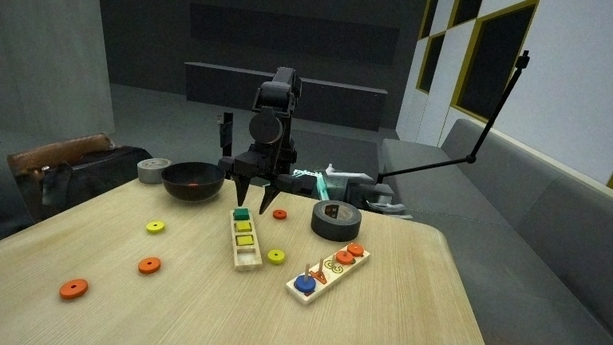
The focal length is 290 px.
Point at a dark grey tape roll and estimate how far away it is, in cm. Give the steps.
Position in the image: (331, 221)
Edge pixels: (312, 216), (359, 225)
Span in the image = √((359 - 312)² + (225 - 216)²) = 48 px
Real span ≈ 11.9 cm
Depth = focal length × real span / span in the image = 290 × 11.9 / 48 = 71.9 cm
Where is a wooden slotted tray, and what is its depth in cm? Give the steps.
Position in the image: (247, 253)
Edge pixels: (232, 240), (256, 238)
Span in the image = √((256 - 232)² + (240 - 238)²) = 24 px
Real span ≈ 5.3 cm
Depth = focal length × real span / span in the image = 290 × 5.3 / 24 = 64.0 cm
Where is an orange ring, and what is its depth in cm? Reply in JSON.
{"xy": [73, 288], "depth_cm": 47.6}
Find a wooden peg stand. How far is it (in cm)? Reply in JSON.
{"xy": [328, 266], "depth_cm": 60.2}
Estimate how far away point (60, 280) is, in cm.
50.0
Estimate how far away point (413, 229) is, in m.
0.810
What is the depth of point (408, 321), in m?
0.513
